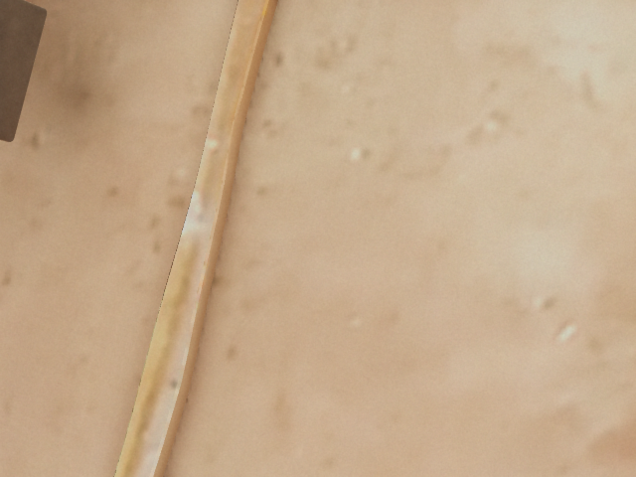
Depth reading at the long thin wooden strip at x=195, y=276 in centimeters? 49.8
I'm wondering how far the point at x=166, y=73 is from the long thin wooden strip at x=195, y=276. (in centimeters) 5.8
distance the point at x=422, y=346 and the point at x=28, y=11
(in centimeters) 11.5
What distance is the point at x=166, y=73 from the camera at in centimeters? 52.7
